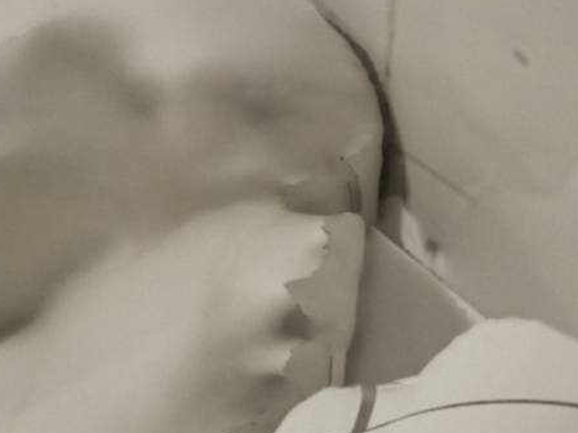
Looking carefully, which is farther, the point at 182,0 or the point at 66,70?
the point at 182,0

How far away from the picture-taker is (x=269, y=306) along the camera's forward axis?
1.021ft

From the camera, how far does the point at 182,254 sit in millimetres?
343

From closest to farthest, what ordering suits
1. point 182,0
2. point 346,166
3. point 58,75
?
point 58,75, point 182,0, point 346,166

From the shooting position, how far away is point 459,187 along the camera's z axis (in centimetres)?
40.3

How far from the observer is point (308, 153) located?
40.3 cm

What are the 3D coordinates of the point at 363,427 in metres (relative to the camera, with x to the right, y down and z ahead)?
(0.029, 0.083, 0.327)

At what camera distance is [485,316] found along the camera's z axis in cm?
42.7

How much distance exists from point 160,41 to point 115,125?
39 millimetres

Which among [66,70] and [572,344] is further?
[66,70]

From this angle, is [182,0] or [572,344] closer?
[572,344]

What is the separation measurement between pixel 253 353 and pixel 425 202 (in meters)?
0.158

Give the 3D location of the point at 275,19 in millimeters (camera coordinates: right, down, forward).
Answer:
(-6, -86, 379)

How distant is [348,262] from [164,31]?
124 mm

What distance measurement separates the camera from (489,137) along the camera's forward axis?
372 millimetres

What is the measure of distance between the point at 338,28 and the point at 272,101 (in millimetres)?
80

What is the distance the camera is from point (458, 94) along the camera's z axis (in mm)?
378

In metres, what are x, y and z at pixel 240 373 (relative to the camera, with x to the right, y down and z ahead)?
(-0.018, 0.057, 0.306)

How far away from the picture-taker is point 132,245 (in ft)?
1.134

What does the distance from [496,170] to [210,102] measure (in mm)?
128

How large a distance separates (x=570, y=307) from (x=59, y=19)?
24.5 cm

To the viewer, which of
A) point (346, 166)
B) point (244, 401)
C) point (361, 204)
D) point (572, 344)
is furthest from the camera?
point (361, 204)

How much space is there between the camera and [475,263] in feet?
1.368
